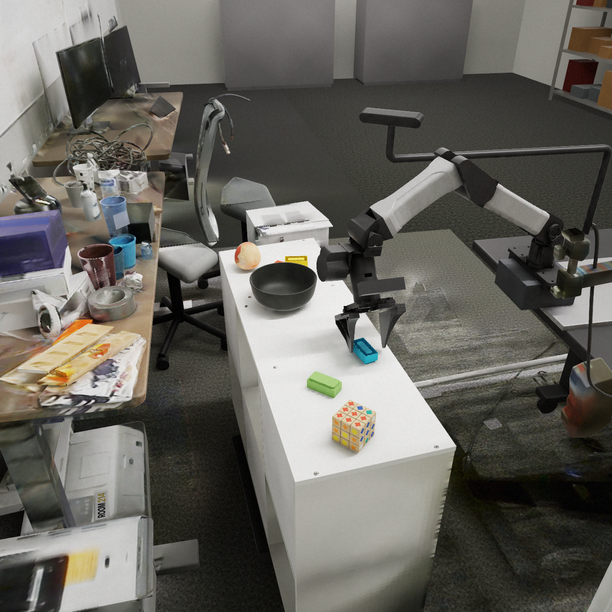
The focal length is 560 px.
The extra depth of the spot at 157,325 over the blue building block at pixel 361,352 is 1.4 m.
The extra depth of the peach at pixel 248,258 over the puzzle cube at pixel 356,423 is 0.6 m.
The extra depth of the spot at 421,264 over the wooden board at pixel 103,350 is 1.8 m.
